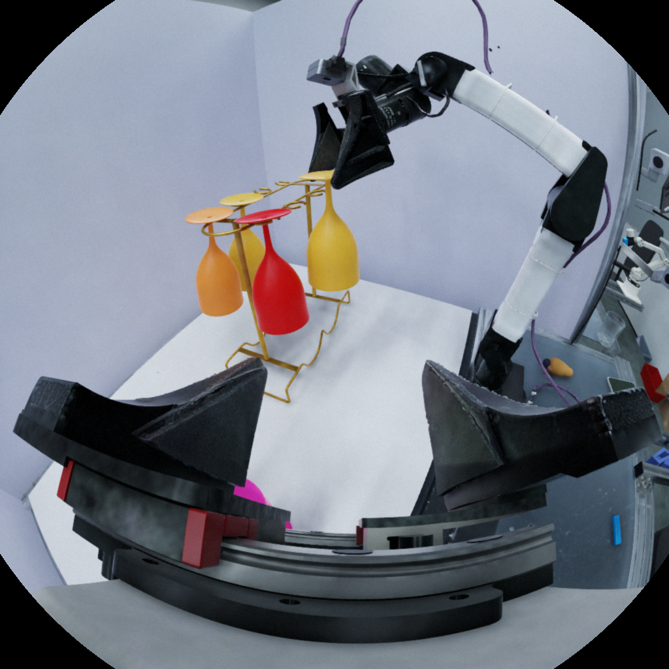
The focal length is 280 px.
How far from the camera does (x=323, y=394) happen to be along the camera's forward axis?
0.531m

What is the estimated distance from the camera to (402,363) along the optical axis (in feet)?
1.904

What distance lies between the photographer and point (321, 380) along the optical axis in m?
0.557

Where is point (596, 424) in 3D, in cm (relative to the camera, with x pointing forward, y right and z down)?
(3.0, 4.5, 1.5)

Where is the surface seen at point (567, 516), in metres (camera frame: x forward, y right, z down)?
(0.286, 0.414, 0.323)

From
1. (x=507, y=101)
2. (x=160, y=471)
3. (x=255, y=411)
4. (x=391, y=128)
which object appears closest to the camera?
(x=160, y=471)

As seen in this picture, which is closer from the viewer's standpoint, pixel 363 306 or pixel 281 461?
pixel 281 461

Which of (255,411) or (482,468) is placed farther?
(255,411)

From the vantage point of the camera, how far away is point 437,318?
0.687 meters

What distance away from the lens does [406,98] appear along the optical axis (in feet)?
0.881

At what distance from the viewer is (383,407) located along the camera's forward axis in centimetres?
50.1

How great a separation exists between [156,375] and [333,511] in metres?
0.512

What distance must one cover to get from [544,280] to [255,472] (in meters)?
0.543

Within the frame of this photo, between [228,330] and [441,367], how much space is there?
651 millimetres

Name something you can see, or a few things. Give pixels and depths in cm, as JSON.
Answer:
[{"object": "gold wine glass rack", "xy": [244, 269], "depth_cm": 40.0}, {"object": "yellow wine glass", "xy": [328, 255], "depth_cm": 36.9}, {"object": "red wine glass", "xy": [283, 314], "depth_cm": 37.6}, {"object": "orange wine glass", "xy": [222, 291], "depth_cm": 41.0}, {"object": "clear container", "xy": [613, 327], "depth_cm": 52.5}]

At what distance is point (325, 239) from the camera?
1.185 feet

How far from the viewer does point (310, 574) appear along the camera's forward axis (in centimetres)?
2.5

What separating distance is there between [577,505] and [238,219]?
741mm
